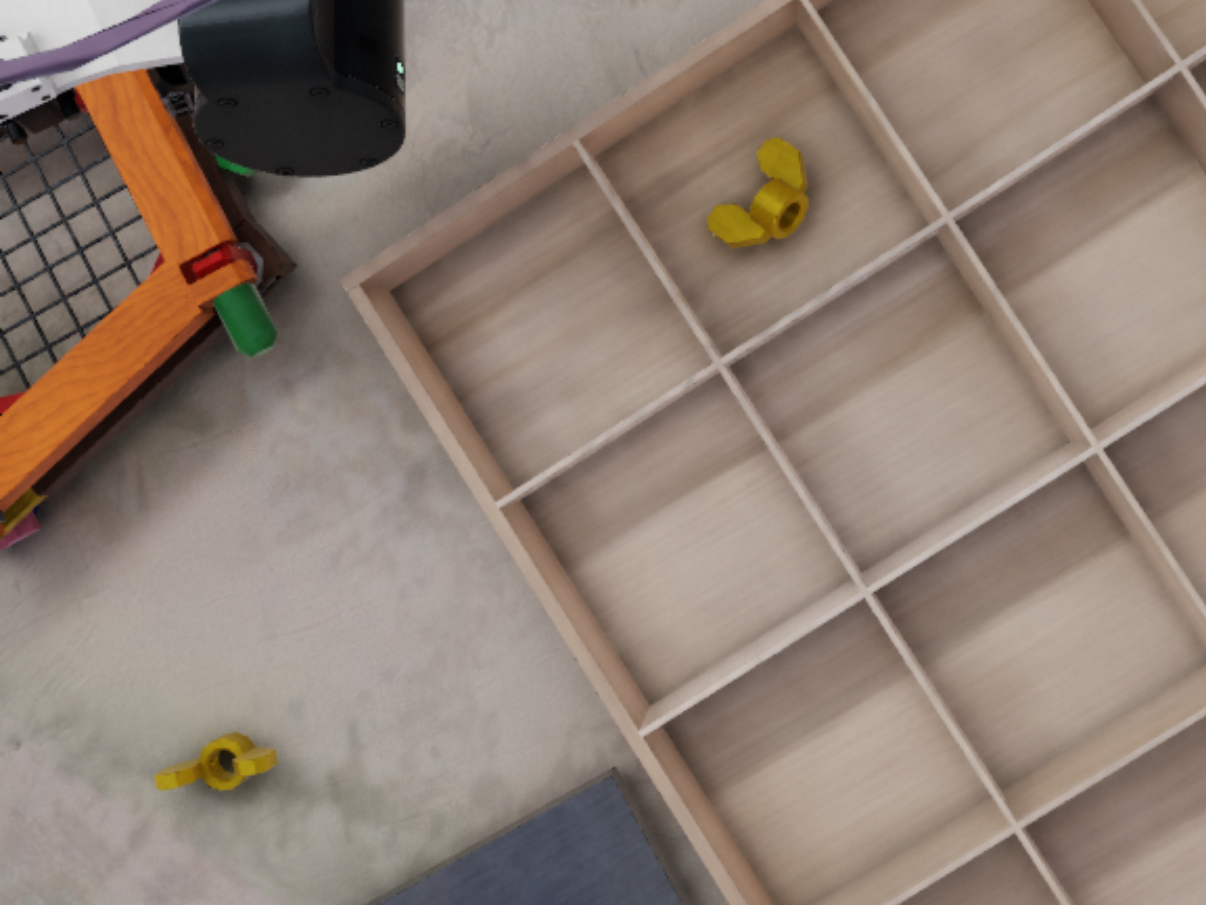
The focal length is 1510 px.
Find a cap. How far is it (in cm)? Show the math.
Pixel: (251, 327)
Edges: (230, 288), (263, 352)
Size in the image = sqrt((263 - 230)^2 + (352 - 288)^2) = 72 px
Physical size ≈ 3.0 cm
Distance = focal length * physical size / size in the image = 1510 * 3.0 / 72 = 62.9 cm
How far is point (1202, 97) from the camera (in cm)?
59.8
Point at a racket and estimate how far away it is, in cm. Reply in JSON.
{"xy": [5, 400], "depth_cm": 64.7}
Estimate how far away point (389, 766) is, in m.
0.669
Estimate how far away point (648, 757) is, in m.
0.610
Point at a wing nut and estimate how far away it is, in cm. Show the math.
Pixel: (776, 216)
Edges: (732, 248), (802, 156)
Size in the image = sqrt((802 - 732)^2 + (248 - 156)^2) = 116 px
Physical size ≈ 4.9 cm
Distance = focal length * physical size / size in the image = 1510 * 4.9 / 116 = 63.8 cm
